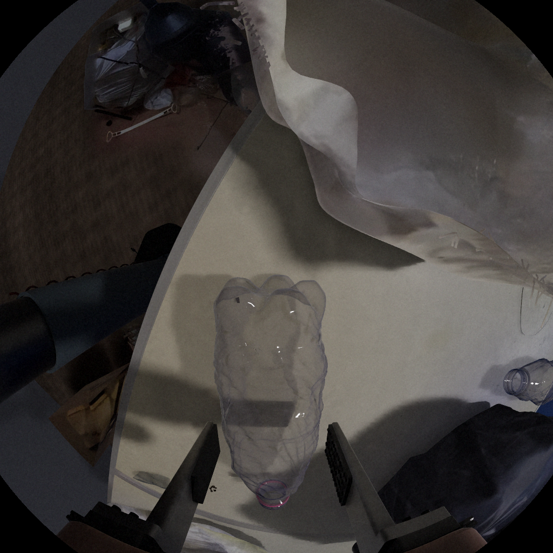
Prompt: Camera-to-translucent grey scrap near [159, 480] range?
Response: 6.7in

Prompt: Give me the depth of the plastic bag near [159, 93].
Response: 32.9in

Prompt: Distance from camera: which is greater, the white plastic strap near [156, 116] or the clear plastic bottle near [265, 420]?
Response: The white plastic strap

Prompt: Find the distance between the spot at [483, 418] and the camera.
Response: 5.5in

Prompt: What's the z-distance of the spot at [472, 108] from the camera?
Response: 4.3in

